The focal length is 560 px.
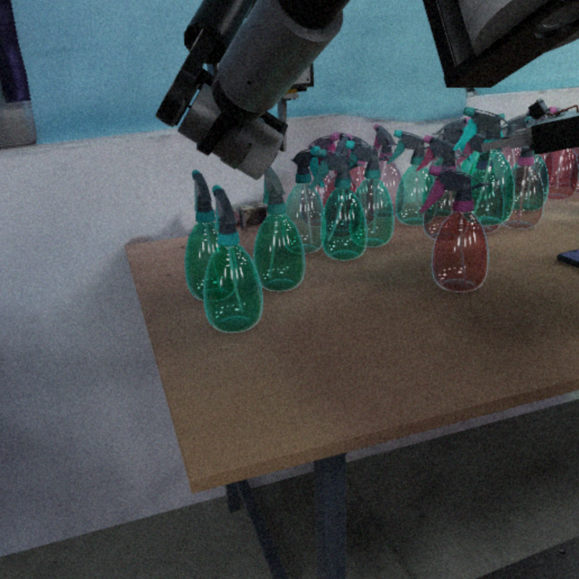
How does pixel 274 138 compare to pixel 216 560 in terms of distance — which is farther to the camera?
pixel 216 560

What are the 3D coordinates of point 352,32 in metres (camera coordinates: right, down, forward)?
(0.139, -0.571, 1.261)

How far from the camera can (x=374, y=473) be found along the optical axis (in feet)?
5.270

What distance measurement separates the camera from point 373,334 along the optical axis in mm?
779

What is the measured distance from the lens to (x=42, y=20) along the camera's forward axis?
3.576ft

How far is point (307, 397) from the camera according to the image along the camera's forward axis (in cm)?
64.6

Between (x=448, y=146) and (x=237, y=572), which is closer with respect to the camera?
(x=448, y=146)

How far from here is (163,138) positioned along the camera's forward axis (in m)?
1.149

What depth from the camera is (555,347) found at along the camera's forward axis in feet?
2.383

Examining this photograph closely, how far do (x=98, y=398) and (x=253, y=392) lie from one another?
0.782 m

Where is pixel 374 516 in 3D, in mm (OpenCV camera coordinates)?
(222, 592, 1460)

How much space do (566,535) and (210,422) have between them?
1181 mm

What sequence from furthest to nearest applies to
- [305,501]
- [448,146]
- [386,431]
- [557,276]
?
[305,501], [448,146], [557,276], [386,431]

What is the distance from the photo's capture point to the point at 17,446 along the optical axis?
128.1 centimetres

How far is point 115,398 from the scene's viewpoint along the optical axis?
1.323 metres

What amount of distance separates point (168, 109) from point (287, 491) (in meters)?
1.233

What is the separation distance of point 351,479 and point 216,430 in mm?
1096
